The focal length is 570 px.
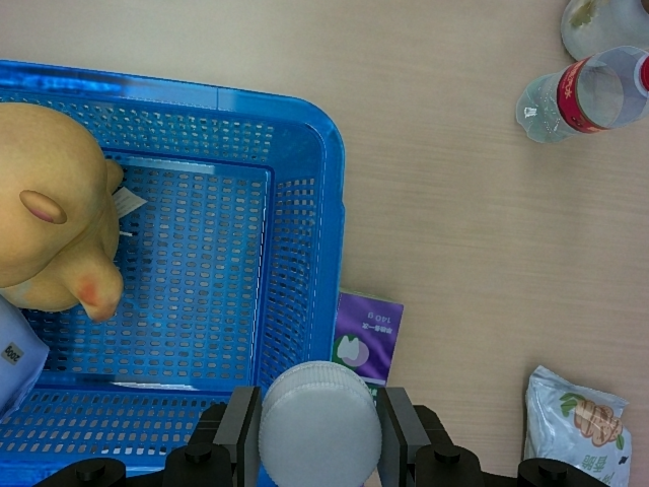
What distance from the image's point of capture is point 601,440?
1.675 feet

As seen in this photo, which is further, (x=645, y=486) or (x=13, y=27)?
(x=645, y=486)

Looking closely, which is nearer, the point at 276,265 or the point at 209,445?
the point at 209,445

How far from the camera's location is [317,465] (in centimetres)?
14.1

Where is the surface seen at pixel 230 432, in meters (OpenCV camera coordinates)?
(-0.020, 0.040, 0.121)

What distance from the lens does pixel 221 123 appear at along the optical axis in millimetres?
396

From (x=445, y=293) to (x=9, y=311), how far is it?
13.79 inches

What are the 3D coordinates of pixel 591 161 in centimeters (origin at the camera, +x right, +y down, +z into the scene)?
(25.2, -7.7, 53.3)

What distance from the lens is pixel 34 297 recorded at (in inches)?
14.69

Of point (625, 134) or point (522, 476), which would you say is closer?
point (522, 476)

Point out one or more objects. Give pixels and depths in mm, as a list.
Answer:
- blue basket (296, 126): 389 mm
- clear bottle (590, 94): 403 mm

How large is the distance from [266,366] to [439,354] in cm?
16.2

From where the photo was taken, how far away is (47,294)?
37.5 centimetres

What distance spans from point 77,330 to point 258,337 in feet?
0.491

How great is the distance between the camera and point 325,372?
14.7 centimetres

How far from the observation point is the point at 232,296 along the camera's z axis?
489mm

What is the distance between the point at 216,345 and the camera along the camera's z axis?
48.9 centimetres

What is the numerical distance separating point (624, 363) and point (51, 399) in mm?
519
